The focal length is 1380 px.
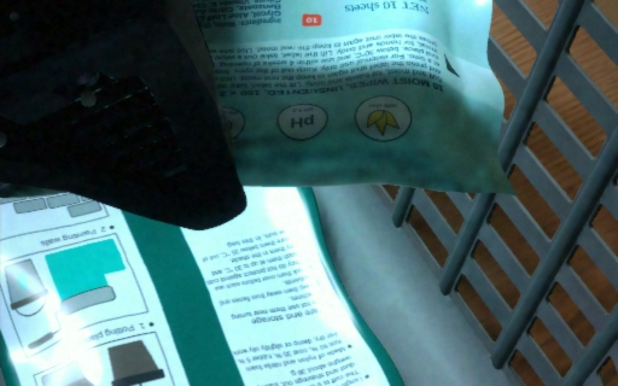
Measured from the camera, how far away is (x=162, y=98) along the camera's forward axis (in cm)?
26.5

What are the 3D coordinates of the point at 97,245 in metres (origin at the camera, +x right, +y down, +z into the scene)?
(-0.083, 0.020, 0.540)

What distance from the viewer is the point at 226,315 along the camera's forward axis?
1.741 feet

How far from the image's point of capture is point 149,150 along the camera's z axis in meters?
0.29

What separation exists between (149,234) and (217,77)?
241 millimetres

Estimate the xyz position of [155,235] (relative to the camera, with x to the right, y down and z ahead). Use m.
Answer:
(-0.061, 0.017, 0.547)

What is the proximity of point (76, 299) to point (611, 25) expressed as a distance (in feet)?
0.75

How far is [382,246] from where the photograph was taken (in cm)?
56.7

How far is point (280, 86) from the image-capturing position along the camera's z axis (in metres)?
0.31

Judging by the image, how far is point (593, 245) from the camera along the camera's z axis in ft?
1.48

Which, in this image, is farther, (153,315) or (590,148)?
(590,148)

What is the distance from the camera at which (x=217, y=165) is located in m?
0.29

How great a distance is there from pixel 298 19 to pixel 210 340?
0.22 meters

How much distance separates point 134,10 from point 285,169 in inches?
2.72

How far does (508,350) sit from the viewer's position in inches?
20.24

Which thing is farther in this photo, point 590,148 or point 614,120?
point 590,148

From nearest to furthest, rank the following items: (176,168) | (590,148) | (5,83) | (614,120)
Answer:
(5,83) < (176,168) < (614,120) < (590,148)

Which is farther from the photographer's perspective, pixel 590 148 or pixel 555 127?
pixel 590 148

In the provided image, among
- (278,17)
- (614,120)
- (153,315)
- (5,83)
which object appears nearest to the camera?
(5,83)

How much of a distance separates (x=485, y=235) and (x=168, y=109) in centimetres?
25.4

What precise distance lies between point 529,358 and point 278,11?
0.22 metres

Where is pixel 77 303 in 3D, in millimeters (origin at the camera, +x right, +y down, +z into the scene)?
(-87, 42, 521)

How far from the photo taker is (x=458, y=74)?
12.59 inches
